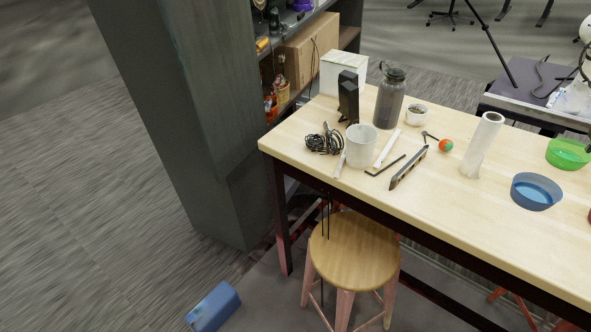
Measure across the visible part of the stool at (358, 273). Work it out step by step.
Physical size ≈ 37.9 cm
Opposite edges: (305, 267), (398, 278)
Apparent size = sqrt((398 - 305)^2 + (278 - 267)^2) = 94 px
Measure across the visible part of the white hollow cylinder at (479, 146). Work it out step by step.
Physical size ≈ 20.7 cm
Opposite edges: (468, 176), (494, 112)
Apparent size = sqrt((494 - 468)^2 + (176 - 112)^2) = 69 px
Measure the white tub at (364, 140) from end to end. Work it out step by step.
Physical size ≈ 14.6 cm
Opposite edges: (361, 123), (363, 169)
Apparent size = sqrt((363 - 361)^2 + (169 - 123)^2) = 46 px
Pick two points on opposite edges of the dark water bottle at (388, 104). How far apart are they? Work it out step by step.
Physical size ≈ 8.9 cm
Opposite edges: (375, 102), (401, 106)
Apparent size = sqrt((401 - 375)^2 + (106 - 102)^2) = 26 px
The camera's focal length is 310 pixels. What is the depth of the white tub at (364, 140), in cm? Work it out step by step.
Distance from the camera = focal length * physical size / apparent size = 310 * 14.6 / 46 = 98.4 cm
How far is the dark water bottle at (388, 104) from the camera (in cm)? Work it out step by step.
Distance from the camera = focal length * physical size / apparent size = 310 * 8.9 / 26 = 106.1 cm
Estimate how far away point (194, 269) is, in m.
1.867
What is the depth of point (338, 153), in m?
1.060
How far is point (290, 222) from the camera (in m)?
2.074
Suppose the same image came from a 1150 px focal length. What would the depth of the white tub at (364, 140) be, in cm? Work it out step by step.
Distance from the camera = focal length * physical size / apparent size = 1150 * 14.6 / 46 = 365.0 cm
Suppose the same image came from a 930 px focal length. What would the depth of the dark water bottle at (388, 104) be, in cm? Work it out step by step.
Distance from the camera = focal length * physical size / apparent size = 930 * 8.9 / 26 = 318.3 cm
